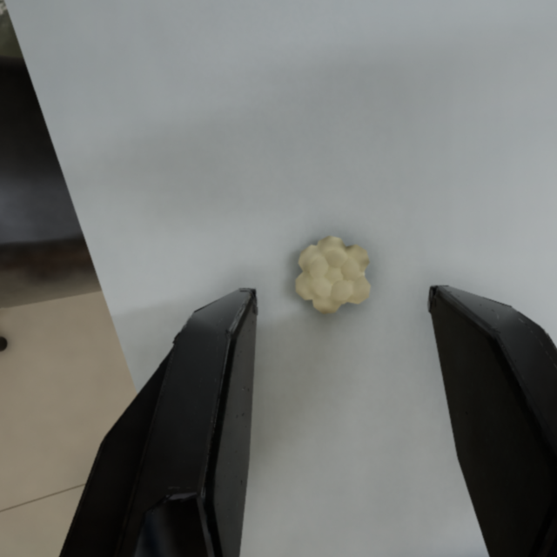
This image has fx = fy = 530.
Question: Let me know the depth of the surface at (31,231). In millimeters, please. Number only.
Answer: 188

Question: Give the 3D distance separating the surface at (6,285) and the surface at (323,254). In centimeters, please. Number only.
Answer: 12.7

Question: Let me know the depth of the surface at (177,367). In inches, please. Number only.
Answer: 2.7

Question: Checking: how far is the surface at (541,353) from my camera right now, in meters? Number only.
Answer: 0.068

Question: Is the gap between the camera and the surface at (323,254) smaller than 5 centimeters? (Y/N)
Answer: N.

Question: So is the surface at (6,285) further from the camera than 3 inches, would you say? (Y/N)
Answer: Y.

